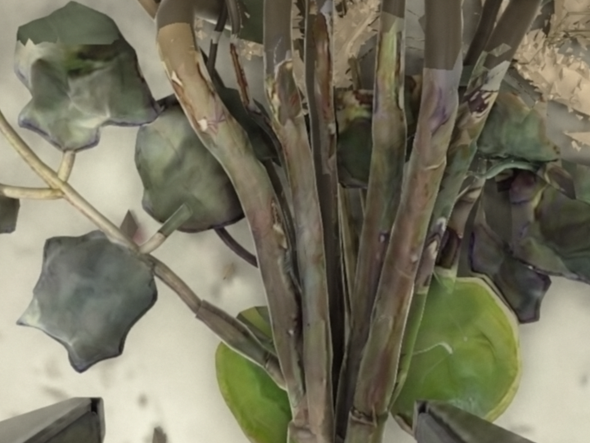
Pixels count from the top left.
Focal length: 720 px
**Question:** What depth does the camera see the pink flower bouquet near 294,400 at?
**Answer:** The distance from the camera to the pink flower bouquet near 294,400 comes out to 9.2 cm.

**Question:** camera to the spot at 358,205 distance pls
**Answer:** In camera coordinates, the spot at 358,205 has a depth of 12.0 cm.

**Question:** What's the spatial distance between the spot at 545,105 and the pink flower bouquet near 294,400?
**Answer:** The direct distance between the spot at 545,105 and the pink flower bouquet near 294,400 works out to 5.0 cm.

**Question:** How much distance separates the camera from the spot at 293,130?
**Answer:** The spot at 293,130 appears at a camera distance of 8.1 cm.

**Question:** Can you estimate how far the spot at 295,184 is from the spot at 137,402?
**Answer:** A string stretched from the spot at 137,402 to the spot at 295,184 would measure 6.1 cm.

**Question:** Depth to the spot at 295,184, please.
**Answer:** From where the picture was taken, the spot at 295,184 is about 8.3 cm away.

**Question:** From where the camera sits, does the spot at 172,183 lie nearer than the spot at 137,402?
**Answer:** Yes

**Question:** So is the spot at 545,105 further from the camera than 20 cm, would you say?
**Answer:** No

